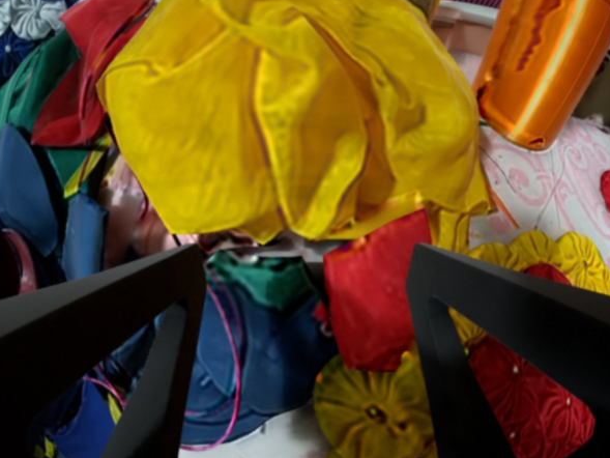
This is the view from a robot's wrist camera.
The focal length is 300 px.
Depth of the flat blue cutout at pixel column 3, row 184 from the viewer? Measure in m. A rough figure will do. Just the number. 0.10
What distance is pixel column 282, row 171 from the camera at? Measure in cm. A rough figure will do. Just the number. 9
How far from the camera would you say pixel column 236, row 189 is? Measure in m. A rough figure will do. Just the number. 0.09
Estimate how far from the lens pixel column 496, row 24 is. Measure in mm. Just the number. 144
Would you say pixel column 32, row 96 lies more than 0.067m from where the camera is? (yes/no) Yes.
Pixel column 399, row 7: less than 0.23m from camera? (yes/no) Yes.
